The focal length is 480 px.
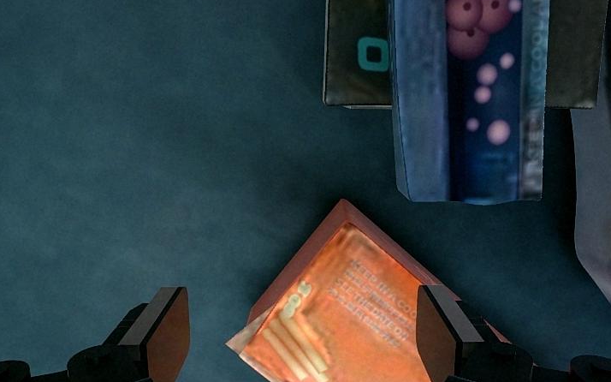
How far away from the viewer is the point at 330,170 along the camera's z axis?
0.26 metres

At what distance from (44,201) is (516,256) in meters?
0.27

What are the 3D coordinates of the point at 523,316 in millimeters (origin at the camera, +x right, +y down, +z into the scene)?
(126, 73, 279)

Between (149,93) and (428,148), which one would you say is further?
(149,93)

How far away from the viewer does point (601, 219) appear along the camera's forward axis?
225 mm

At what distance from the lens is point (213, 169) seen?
26.6 cm

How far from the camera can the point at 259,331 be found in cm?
23.0

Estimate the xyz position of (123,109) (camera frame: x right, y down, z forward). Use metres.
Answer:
(-0.098, -0.044, 0.261)

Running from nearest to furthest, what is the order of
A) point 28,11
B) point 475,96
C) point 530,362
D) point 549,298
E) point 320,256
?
point 530,362
point 475,96
point 320,256
point 28,11
point 549,298

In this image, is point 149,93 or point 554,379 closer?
point 554,379

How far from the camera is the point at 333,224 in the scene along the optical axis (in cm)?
23.7

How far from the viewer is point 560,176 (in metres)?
0.26

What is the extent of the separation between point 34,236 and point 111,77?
0.335 ft

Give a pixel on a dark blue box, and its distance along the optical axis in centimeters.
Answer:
(452, 59), 15.4 centimeters

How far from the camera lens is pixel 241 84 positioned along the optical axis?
0.841ft

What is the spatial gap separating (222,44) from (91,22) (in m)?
0.07

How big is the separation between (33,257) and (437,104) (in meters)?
0.24

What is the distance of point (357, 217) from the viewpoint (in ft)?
0.80
